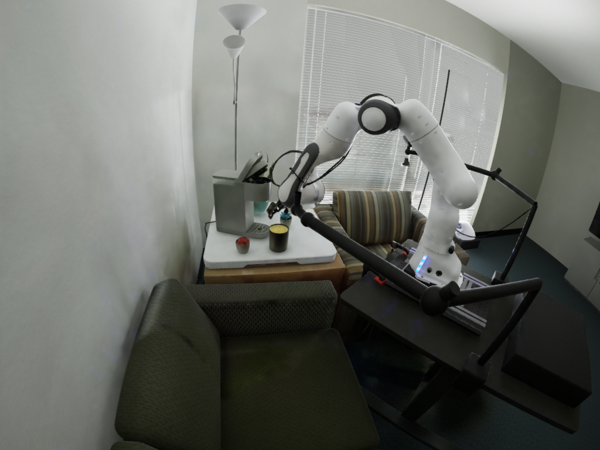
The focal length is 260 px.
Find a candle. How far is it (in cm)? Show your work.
Location: (278, 234)
Edge pixels: (279, 223), (279, 252)
Span in pixels = 252 − 223 = 29 px
Actual span ≈ 12.9 cm
Distance from the camera = focal length × actual span ÷ span in pixels = 260 × 12.9 ÷ 29 = 115.7 cm
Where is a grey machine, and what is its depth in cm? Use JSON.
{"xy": [238, 212], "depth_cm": 116.7}
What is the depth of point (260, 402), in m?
0.727
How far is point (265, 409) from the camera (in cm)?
70.5
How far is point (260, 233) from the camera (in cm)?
120.8
